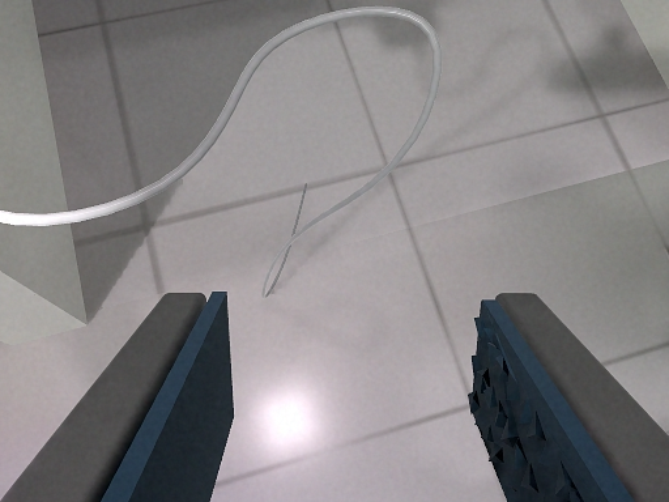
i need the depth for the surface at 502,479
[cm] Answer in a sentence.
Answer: It's 7.1 cm away.
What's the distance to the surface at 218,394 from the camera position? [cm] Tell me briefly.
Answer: Roughly 7.7 cm from the viewpoint.
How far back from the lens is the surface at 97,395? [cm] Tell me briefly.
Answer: Somewhere near 5.8 cm.
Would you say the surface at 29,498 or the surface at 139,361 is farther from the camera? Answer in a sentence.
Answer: The surface at 139,361 sits farther back.
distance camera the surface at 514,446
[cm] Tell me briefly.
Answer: Roughly 6.8 cm from the viewpoint.
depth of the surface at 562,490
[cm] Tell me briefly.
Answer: Estimated at 5.1 cm.
